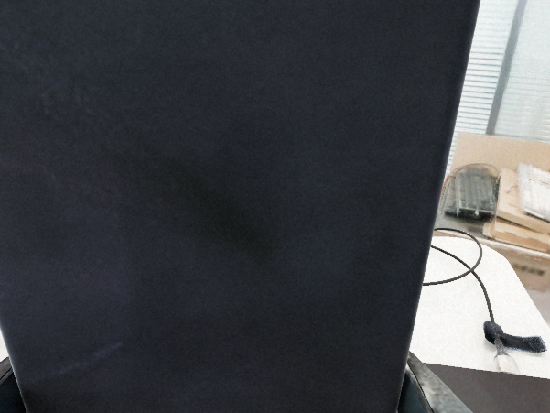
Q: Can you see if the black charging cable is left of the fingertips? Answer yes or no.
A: No.
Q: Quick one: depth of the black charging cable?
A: 0.396 m.
